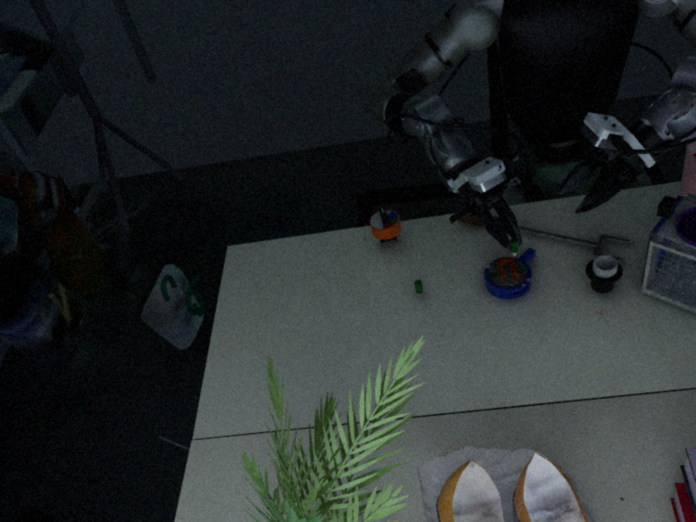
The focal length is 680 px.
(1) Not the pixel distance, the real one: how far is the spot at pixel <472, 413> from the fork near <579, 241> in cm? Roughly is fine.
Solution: About 34 cm
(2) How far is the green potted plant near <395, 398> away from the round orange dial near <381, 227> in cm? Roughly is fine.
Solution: About 52 cm
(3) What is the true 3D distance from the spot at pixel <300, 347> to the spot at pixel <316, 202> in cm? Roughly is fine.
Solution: About 157 cm
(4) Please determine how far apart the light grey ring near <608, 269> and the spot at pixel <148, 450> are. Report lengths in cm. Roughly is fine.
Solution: About 139 cm
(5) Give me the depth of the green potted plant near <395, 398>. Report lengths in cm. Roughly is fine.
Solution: About 62 cm
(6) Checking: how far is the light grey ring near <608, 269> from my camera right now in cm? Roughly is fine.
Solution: About 98 cm
